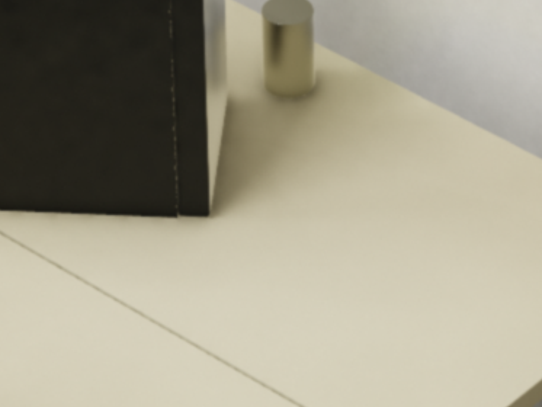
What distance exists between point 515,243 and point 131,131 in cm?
36.4

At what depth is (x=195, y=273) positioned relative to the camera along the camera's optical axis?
3.76 meters

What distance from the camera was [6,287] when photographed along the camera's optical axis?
375.0 centimetres

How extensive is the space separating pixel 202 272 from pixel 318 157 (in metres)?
0.20

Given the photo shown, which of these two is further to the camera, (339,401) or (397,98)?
(397,98)

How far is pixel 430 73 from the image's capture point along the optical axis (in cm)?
407.7

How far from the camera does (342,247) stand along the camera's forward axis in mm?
3786

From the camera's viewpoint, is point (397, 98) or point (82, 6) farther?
point (397, 98)

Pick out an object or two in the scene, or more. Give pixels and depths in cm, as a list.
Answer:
- tin (284, 16): 391.2 cm

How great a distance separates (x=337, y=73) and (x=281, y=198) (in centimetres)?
19.6

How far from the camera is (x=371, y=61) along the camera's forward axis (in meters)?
4.13

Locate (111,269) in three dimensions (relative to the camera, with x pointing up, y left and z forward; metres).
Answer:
(-0.060, 0.145, 3.767)

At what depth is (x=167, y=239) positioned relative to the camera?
379.9cm

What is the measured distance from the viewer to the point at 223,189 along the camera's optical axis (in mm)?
3853

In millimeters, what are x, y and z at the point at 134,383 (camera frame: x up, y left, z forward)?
(-157, 120, 3647)

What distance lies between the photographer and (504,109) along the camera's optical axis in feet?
13.21

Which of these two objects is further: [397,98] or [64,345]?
[397,98]

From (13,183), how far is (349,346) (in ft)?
1.19
